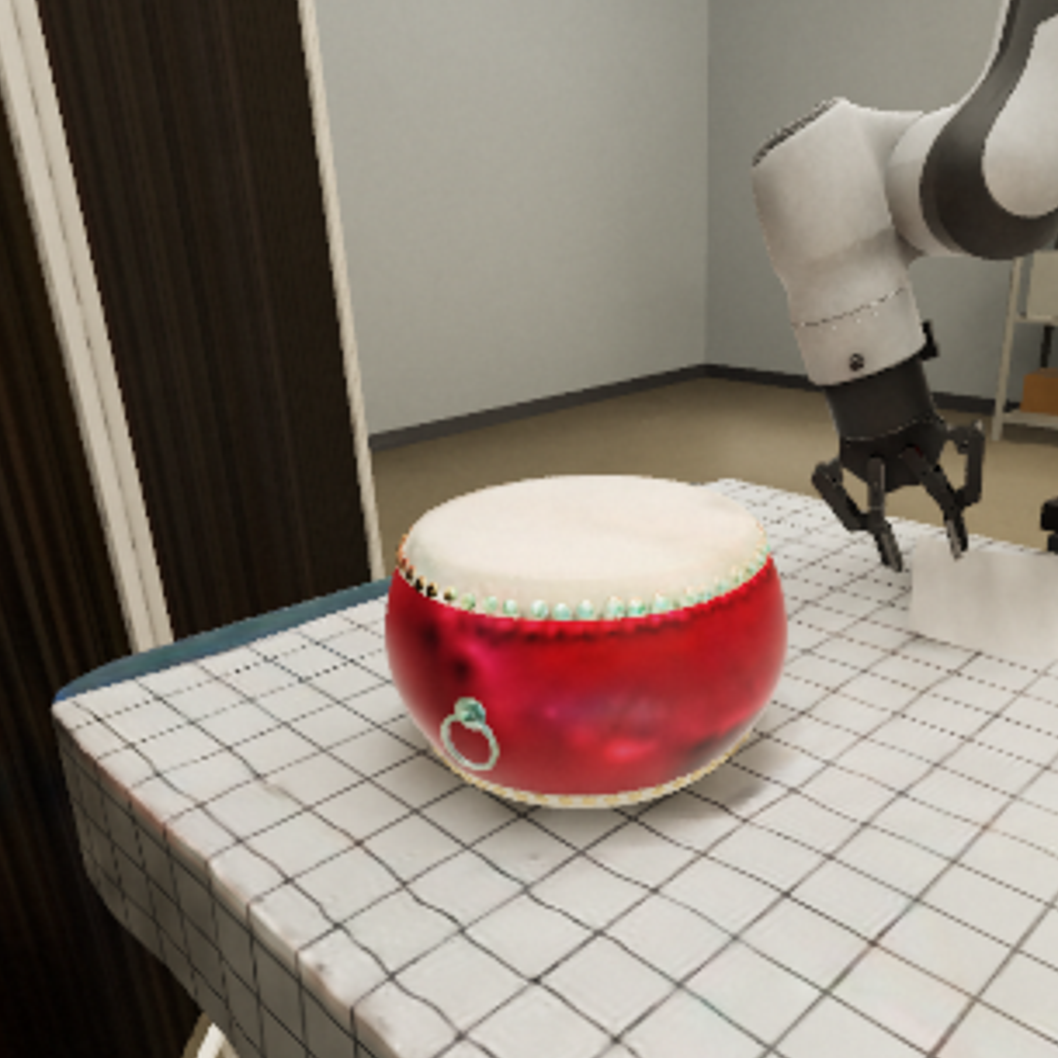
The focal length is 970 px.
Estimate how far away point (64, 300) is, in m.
0.821
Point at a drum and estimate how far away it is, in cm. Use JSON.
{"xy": [497, 629], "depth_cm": 47.1}
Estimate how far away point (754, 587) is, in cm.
51.4
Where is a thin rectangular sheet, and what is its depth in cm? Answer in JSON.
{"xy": [948, 608], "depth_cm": 75.8}
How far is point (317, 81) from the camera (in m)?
1.231
